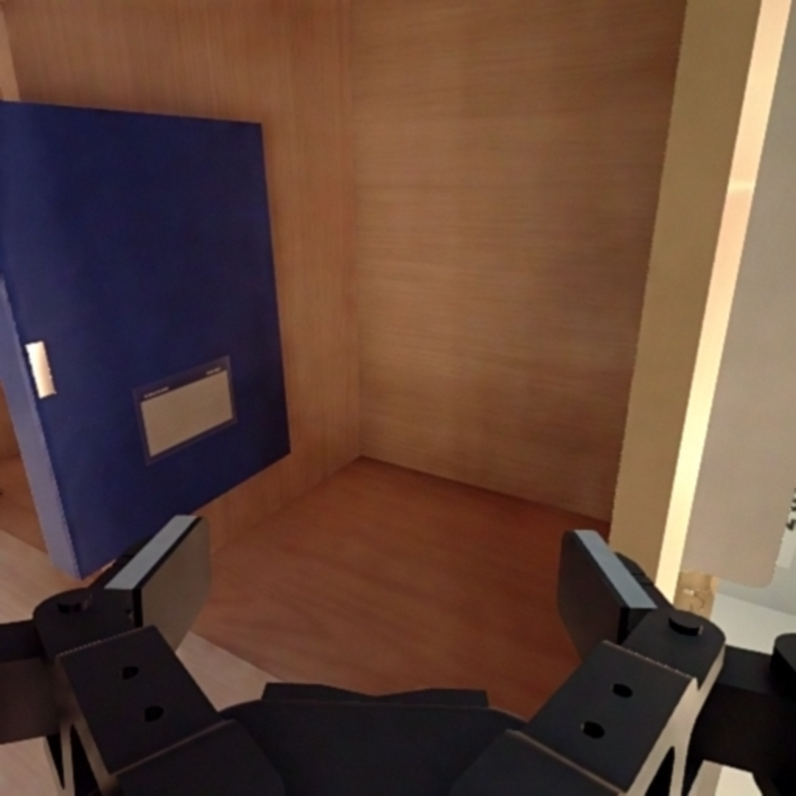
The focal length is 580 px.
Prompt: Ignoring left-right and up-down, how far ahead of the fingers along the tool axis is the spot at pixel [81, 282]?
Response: Around 252 millimetres.

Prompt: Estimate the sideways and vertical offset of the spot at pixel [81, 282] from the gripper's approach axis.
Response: Left by 207 millimetres, up by 69 millimetres.

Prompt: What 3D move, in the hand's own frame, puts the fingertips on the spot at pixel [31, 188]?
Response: Left by 217 millimetres, up by 124 millimetres, forward by 226 millimetres.

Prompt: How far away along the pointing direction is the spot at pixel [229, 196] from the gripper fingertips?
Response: Around 363 millimetres.

